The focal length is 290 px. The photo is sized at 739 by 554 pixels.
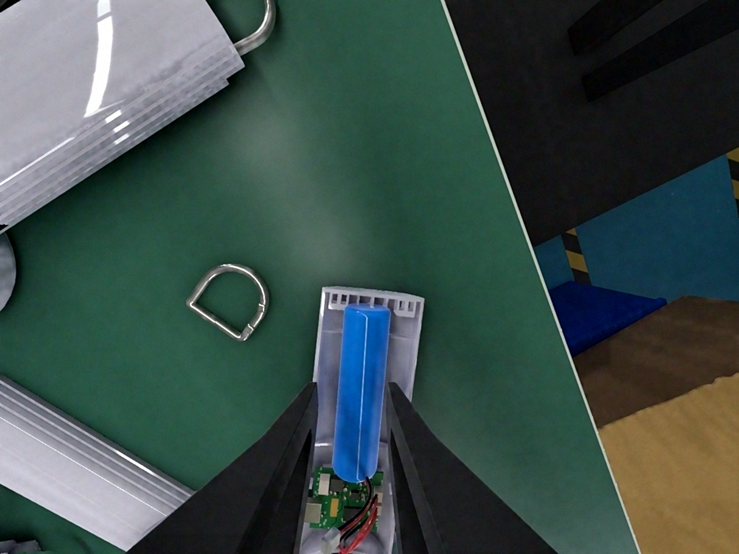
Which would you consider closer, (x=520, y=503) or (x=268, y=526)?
(x=268, y=526)

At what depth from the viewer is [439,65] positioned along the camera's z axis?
0.359ft

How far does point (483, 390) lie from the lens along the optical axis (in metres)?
0.14

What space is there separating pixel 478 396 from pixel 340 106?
14.2 cm

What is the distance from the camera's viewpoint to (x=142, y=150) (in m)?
0.11

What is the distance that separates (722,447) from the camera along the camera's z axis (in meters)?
0.29

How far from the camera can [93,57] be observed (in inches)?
3.09

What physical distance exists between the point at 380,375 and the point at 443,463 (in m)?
0.05

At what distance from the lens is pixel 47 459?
4.83 inches

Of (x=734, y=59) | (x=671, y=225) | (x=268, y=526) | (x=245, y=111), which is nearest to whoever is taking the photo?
(x=268, y=526)

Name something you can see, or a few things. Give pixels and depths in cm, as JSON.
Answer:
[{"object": "blue battery", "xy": [350, 420], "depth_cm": 10.9}]

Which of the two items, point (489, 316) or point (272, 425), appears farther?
point (489, 316)

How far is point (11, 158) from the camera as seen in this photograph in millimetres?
80

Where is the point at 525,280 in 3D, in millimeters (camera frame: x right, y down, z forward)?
(70, 2, 129)

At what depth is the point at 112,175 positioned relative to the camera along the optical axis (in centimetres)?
11.2

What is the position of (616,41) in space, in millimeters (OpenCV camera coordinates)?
(489, -466, 569)

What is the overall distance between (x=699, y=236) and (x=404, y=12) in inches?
52.74

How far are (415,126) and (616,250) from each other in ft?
3.69
